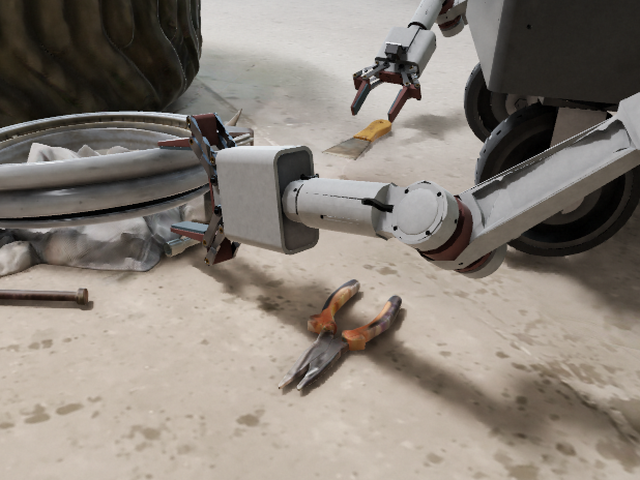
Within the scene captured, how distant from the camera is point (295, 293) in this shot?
0.631m

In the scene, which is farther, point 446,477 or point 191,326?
point 191,326

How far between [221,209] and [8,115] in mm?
513

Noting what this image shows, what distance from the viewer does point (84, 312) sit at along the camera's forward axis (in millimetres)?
579

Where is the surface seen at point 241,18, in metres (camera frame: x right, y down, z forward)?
(-0.277, -0.786, 2.284)

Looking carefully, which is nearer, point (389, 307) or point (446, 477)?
point (446, 477)

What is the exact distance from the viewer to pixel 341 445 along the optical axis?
17.70 inches

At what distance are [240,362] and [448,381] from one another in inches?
6.77

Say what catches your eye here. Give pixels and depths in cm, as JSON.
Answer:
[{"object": "metal scraper", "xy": [347, 151], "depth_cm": 102.3}, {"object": "long rusty rod", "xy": [49, 295], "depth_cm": 58.1}, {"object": "orange needle nose pliers", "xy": [326, 325], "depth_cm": 56.0}]

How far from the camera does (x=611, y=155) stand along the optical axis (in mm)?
393

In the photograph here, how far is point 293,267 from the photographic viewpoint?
0.678 metres

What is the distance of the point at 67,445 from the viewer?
0.434m

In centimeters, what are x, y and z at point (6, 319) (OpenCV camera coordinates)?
(-27.7, 7.0, 56.3)

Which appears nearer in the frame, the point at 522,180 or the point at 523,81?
the point at 522,180

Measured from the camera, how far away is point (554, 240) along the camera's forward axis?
0.692 metres

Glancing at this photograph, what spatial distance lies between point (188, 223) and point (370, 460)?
325 mm

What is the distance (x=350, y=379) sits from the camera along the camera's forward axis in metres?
0.516

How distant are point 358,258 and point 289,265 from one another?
8.0 cm
